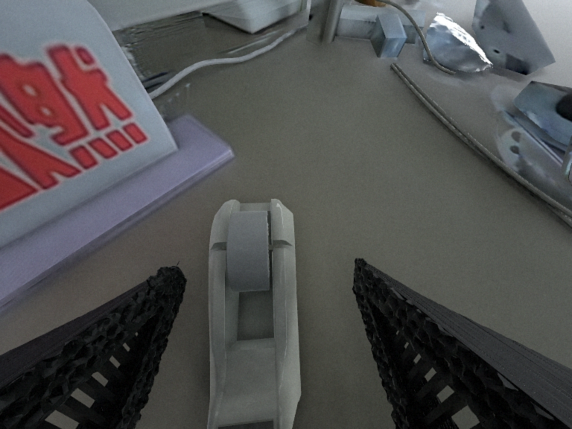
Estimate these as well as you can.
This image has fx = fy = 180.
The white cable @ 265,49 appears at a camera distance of 290 mm.
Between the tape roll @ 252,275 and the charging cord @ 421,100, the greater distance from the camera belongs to the charging cord.
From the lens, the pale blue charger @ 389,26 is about 304 mm away.
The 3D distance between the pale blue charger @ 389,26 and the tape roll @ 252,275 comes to 456 mm.
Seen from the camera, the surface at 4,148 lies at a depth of 102 mm.
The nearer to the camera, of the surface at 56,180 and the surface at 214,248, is the surface at 214,248.
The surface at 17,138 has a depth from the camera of 104 mm.
